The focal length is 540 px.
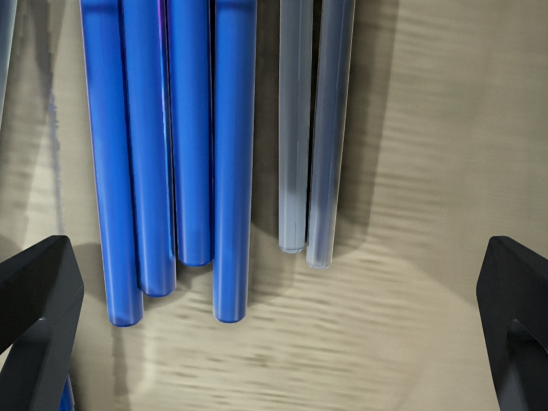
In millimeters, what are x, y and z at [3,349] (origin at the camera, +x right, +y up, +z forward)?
(-38, -20, 77)

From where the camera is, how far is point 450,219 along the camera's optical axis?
0.171 meters

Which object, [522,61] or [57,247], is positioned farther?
[522,61]

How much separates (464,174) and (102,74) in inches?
4.38

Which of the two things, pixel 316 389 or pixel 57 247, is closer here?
pixel 57 247

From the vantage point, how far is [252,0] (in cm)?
15.0

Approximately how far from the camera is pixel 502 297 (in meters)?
0.090

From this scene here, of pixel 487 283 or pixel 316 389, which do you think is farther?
pixel 316 389

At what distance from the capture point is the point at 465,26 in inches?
6.28

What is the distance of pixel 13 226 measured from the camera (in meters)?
0.174

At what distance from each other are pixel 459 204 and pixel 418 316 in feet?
0.128

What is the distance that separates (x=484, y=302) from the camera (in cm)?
9.8

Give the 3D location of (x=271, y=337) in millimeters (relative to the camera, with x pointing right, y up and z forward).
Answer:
(-1, -44, 181)

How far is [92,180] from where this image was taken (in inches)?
6.73

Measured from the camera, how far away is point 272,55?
162mm

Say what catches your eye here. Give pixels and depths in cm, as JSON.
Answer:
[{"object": "clear pen", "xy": [327, 157], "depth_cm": 15.9}, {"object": "bright blue pen", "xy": [182, 41], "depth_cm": 15.0}]

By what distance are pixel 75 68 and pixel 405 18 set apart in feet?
0.324

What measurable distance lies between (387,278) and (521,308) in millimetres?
94
